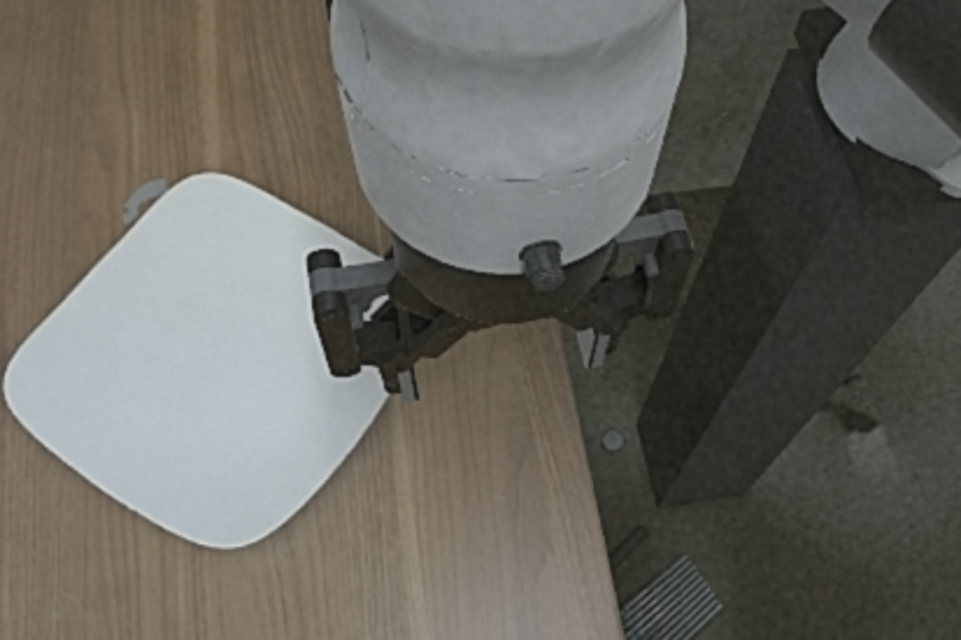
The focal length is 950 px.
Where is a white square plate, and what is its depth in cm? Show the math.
Location: (180, 329)
Edges: (109, 493), (324, 225)
Apparent size = √((324 − 109)² + (493 − 225)²) = 344 px
Real size ≈ 21.0 cm
Distance = focal length × real size ÷ apparent size = 950 × 21.0 ÷ 344 = 58.0 cm
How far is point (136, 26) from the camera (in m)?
0.726
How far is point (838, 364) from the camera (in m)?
1.001
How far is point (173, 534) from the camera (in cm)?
55.3
